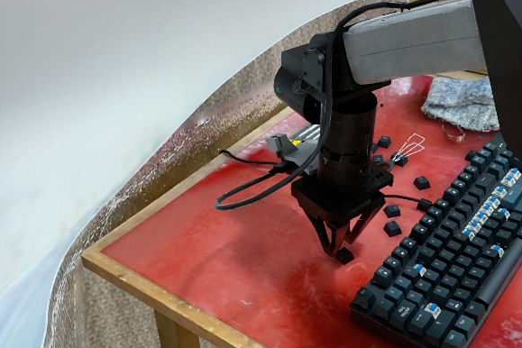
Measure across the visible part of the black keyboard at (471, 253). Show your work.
Actual span ≈ 12.4 cm
Endpoints: (419, 220), (511, 279)
Apparent span = √((511 − 419)² + (279 − 220)²) = 109 px
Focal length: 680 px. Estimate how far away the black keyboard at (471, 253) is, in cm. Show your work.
Depth = focal length × actual span / apparent span = 680 × 12.4 / 109 = 77.4 cm
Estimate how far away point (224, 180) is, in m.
0.96
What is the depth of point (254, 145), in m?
1.02
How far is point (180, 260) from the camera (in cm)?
83.0
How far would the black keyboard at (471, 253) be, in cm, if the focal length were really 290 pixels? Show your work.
Depth = focal length × actual span / apparent span = 290 × 12.4 / 109 = 33.0 cm
